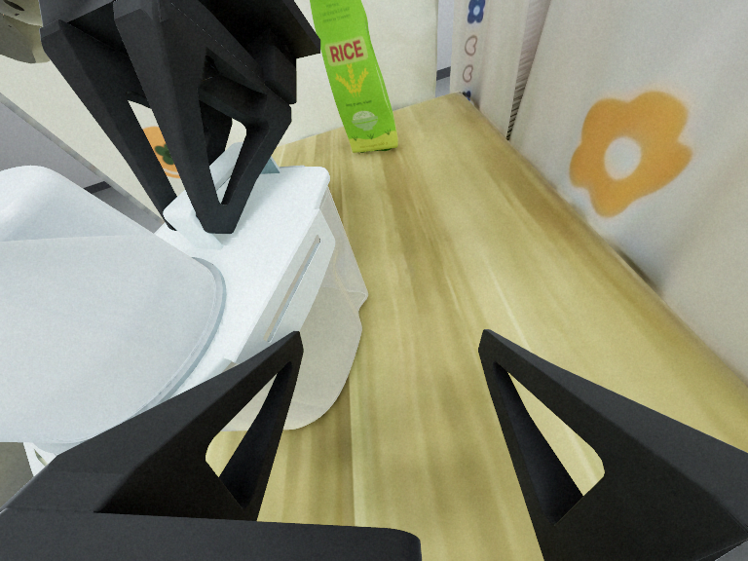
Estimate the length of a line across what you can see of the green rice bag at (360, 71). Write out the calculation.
Real size ≈ 8.2 cm
Endpoints: (329, 80), (379, 67)
Apparent size = sqrt((379 - 329)^2 + (80 - 67)^2) = 52 px
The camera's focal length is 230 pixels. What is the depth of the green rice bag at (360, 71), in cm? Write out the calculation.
Distance = focal length * real size / apparent size = 230 * 8.2 / 52 = 36.3 cm
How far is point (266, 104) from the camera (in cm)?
11.5
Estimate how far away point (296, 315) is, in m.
0.116
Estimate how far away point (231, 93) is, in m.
0.106
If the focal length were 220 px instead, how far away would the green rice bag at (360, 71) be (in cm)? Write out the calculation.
Distance = focal length * real size / apparent size = 220 * 8.2 / 52 = 34.7 cm
